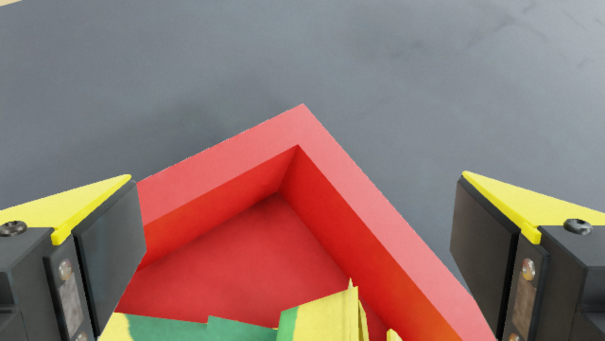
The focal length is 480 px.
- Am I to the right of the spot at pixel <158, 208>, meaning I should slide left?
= yep
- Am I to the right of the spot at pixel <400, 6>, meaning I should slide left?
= nope
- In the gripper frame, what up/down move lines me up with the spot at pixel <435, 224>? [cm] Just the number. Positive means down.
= 10.0
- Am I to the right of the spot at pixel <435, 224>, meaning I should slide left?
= nope
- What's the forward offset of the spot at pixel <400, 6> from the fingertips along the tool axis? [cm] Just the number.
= 39.3
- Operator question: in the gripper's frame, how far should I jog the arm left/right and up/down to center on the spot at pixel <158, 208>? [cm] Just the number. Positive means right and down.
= -6.8, 4.5
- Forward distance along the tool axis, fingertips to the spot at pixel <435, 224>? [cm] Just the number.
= 20.8
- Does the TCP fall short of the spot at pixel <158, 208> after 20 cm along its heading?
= nope
